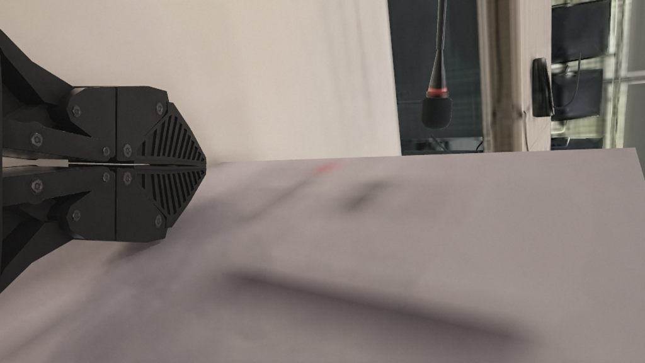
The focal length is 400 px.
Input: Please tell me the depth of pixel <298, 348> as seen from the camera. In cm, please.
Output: It's about 9.2 cm away.
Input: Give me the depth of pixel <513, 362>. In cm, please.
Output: Pixel <513, 362> sits about 7.7 cm away.
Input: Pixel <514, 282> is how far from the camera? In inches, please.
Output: 3.8 in.
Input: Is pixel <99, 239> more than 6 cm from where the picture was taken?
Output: yep
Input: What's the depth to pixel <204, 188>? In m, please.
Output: Looks like 0.224 m.
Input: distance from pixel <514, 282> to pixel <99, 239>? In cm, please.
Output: My estimate is 11.8 cm.
